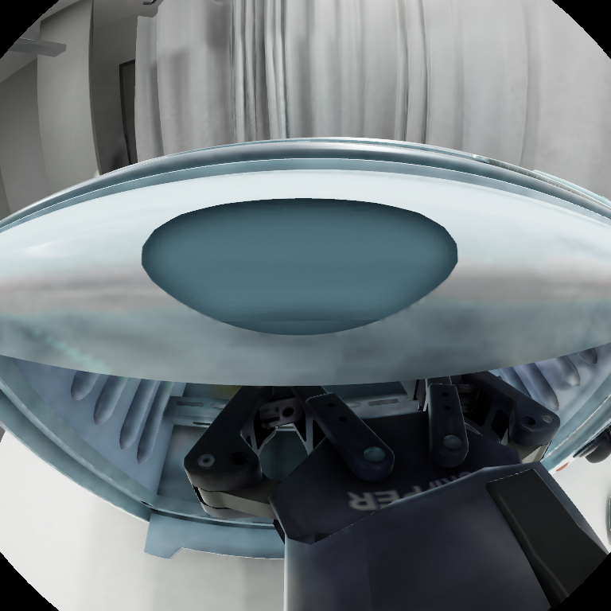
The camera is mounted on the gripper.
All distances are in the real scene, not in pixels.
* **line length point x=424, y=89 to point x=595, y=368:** 149 centimeters
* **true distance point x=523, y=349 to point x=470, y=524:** 3 centimeters
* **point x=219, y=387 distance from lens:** 19 centimeters
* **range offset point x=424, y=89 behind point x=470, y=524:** 93 centimeters
